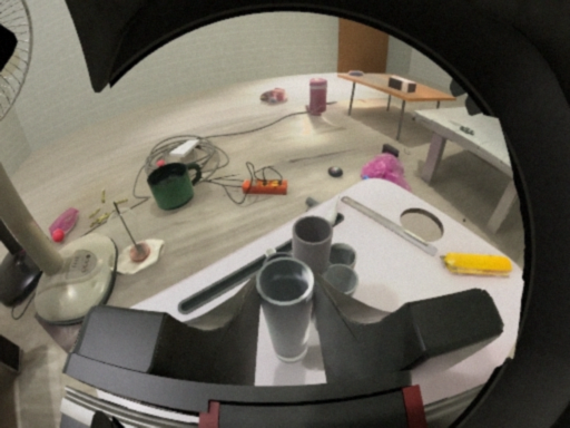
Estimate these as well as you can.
How far is the floor fan at (84,265) from me, looking through this camera in centimetres? Digits only.

56.3

Any idea how far the low bench at (492,140) is from the point at (90,224) in centimetres? Digits only.

155.5

If you stretched a string from the tissue at (154,244) straight to the orange power strip at (256,184), how long would it be in centimetres? Digits only.

40.9

Roughly how far is the green mug at (170,196) from the floor fan at (84,265) in the actual scene in centimetres? Digits only.

37.2

So which is further, the pipe at (294,307) or the orange power strip at (256,184)?

orange power strip

How far does the camera sit from the tissue at (154,244) in centimetres? Digits only.

71.1

